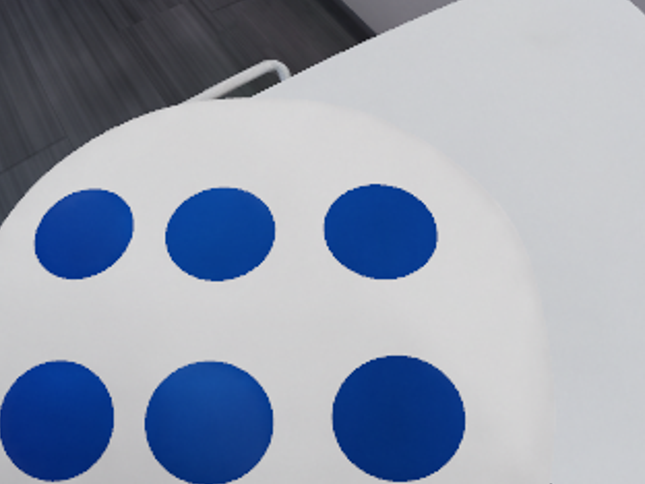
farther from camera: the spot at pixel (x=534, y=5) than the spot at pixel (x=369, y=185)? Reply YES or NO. YES.
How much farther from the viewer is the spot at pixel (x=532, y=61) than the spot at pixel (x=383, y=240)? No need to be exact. 17 centimetres.
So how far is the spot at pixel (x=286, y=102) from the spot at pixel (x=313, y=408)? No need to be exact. 5 centimetres.
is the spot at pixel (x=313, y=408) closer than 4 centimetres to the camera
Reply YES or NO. NO.
